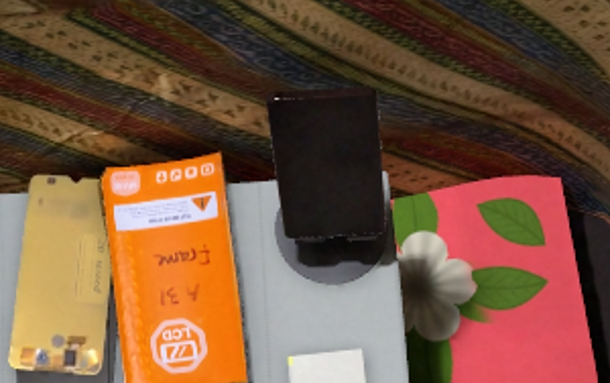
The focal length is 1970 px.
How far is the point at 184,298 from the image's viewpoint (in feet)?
4.53

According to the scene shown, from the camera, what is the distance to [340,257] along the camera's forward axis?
1.42 meters

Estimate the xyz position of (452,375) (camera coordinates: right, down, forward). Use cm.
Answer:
(11.9, 14.9, 159.5)

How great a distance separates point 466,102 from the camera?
1440mm

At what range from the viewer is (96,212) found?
56.34 inches

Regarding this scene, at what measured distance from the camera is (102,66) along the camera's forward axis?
1.27 m

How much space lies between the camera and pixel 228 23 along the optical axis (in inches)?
48.13

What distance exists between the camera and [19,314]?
1410 mm

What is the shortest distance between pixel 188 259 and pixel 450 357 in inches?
11.91

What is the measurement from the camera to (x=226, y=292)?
4.555ft

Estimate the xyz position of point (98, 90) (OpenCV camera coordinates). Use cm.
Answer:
(-13.8, -6.7, 131.6)

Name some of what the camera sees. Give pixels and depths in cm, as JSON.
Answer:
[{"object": "orange rectangular package", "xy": [167, 337], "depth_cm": 137.4}]

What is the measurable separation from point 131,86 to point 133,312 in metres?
0.17

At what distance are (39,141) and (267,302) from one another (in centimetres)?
20.0
